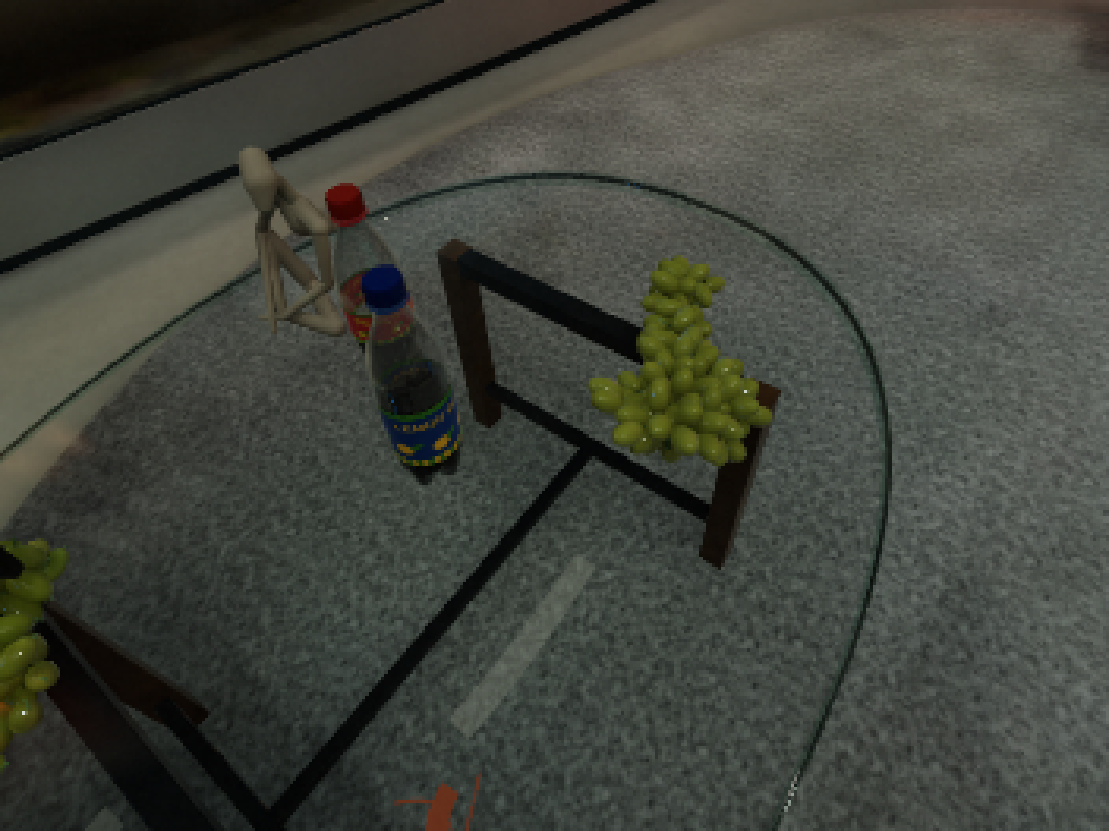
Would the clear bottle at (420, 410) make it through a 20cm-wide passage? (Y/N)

Y

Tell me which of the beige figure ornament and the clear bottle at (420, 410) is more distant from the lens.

the beige figure ornament

